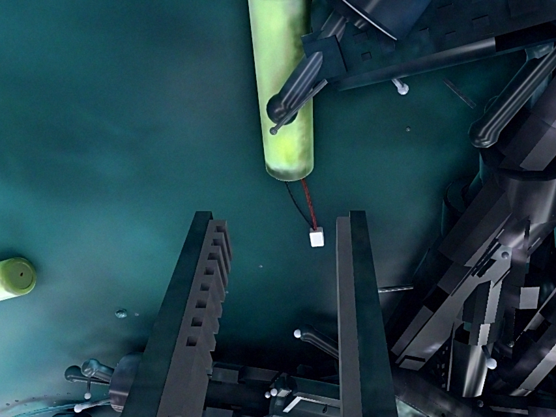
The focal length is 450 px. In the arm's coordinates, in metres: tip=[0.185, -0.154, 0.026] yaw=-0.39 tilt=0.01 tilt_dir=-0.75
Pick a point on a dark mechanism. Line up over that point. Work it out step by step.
Dark mechanism: pixel (467, 364)
Spot straight below the gripper: (287, 164)
Error right in the picture ≈ 0.064 m
Error up in the picture ≈ -0.083 m
Picture right, in the arm's axes = (cos(yaw), sin(yaw)) = (cos(-0.39), sin(-0.39)) = (0.925, -0.380)
Picture up, in the arm's axes = (-sin(yaw), cos(yaw)) = (0.380, 0.925)
Move = error right · picture right + error up · picture up = 0.064 · (0.925, -0.380) + (-0.083) · (0.380, 0.925) = (0.028, -0.101) m
Target = tip + move = (0.185, -0.154) + (0.028, -0.101) = (0.213, -0.255) m
Length of the move = √(0.028² + (-0.101)²) = 0.105 m
Lined up before moving (within 0.02 m)? 0.105 ≥ 0.02, so no
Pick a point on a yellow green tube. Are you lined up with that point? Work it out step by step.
Yellow green tube: pixel (4, 277)
Spot straight below the gripper: (287, 164)
Error right in the picture ≈ -0.106 m
Error up in the picture ≈ -0.052 m
Picture right, in the arm's axes = (cos(yaw), sin(yaw)) = (cos(-0.39), sin(-0.39)) = (0.925, -0.380)
Picture up, in the arm's axes = (-sin(yaw), cos(yaw)) = (0.380, 0.925)
Move = error right · picture right + error up · picture up = -0.106 · (0.925, -0.380) + (-0.052) · (0.380, 0.925) = (-0.118, -0.008) m
Target = tip + move = (0.185, -0.154) + (-0.118, -0.008) = (0.067, -0.162) m
Length of the move = √((-0.118)² + (-0.008)²) = 0.118 m
Lined up (within 0.02 m)? 0.118 ≥ 0.02, so no
